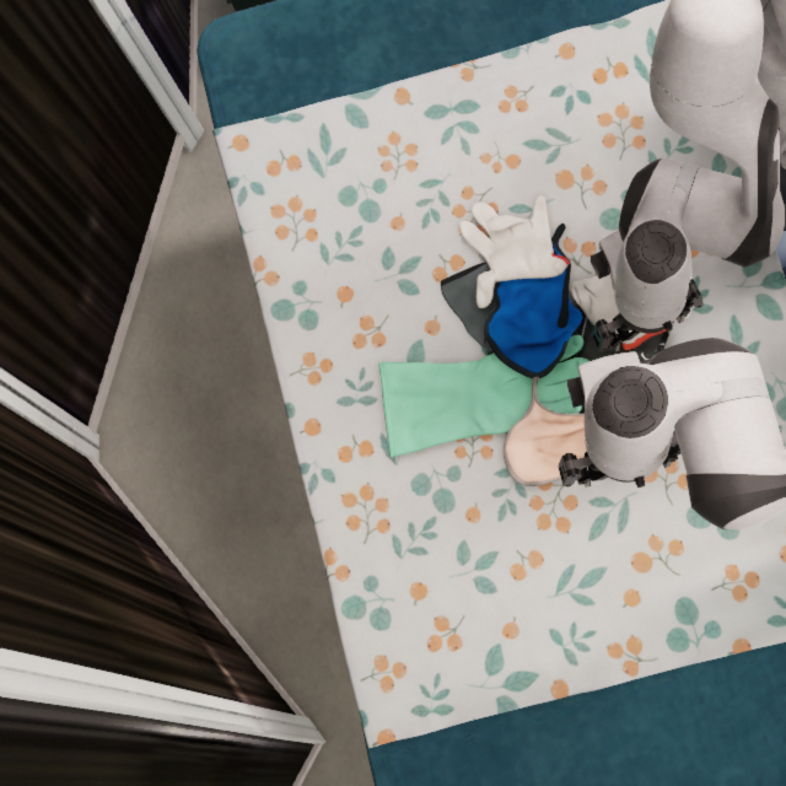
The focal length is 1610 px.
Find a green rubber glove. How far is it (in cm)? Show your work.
Pixel: (437, 409)
Opposite edges: (383, 410), (531, 393)
Size in the image = √((531 - 383)² + (410 - 393)²) = 149 px
Actual size ≈ 20.2 cm
Depth = focal length · actual size / size in the image = 1610 · 20.2 / 149 = 218.3 cm
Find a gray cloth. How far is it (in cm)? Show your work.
Pixel: (463, 302)
Opposite edges: (463, 270), (475, 340)
Size in the image = √((475 - 463)² + (340 - 270)²) = 71 px
Actual size ≈ 10.1 cm
Depth = focal length · actual size / size in the image = 1610 · 10.1 / 71 = 229.0 cm
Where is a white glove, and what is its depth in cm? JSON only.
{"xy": [532, 241], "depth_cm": 221.8}
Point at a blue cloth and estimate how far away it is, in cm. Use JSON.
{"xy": [529, 310], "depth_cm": 219.0}
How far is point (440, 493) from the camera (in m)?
2.159
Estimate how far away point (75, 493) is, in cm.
250.4
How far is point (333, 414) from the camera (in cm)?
220.3
